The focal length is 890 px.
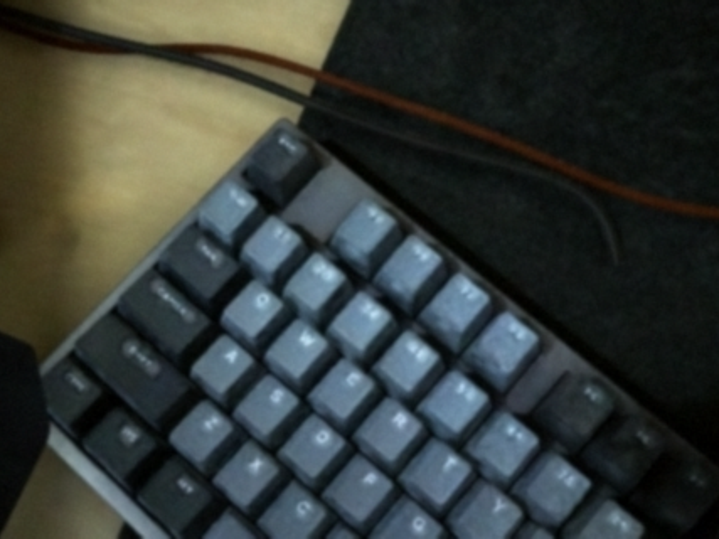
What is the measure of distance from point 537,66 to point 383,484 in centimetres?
17.4

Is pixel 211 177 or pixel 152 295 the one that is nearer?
pixel 152 295

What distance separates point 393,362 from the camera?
0.269 metres

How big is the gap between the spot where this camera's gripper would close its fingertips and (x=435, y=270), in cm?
18.2

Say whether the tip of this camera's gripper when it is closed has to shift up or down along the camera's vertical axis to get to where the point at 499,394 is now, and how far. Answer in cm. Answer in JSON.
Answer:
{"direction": "down", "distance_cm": 2.7}

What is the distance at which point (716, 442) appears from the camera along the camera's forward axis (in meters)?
0.297

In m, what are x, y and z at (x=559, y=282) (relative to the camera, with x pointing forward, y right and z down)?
(0.314, 0.071, 0.004)

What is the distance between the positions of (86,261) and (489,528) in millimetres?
168

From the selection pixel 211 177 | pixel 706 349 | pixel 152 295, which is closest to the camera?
pixel 152 295

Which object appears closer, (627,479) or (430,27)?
(627,479)

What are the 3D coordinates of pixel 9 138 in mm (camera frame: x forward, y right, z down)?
(334, -132, -49)

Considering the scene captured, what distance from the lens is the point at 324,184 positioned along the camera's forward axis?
29.9 cm

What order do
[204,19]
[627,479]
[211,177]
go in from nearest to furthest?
[627,479] < [211,177] < [204,19]

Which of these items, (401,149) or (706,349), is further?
(401,149)

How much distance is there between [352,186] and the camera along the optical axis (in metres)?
0.298

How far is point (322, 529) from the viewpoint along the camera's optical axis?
0.267 m

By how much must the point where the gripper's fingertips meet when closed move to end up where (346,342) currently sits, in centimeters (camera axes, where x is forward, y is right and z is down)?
(18.0, -0.7, 1.0)

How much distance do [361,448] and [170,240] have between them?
93 mm

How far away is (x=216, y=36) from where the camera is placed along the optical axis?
349 mm

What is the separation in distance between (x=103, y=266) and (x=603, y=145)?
18.9cm

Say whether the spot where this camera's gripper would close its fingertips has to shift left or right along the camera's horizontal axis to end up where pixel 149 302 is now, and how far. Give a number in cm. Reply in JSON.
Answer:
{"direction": "left", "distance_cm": 7.0}

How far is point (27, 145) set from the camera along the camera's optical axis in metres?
0.333

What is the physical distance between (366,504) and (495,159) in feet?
0.439

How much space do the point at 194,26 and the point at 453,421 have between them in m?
0.190

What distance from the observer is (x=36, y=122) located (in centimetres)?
33.6

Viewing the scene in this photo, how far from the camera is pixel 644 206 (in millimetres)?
324

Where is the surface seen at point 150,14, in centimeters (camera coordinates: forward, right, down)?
(35.2, -8.3, -10.1)
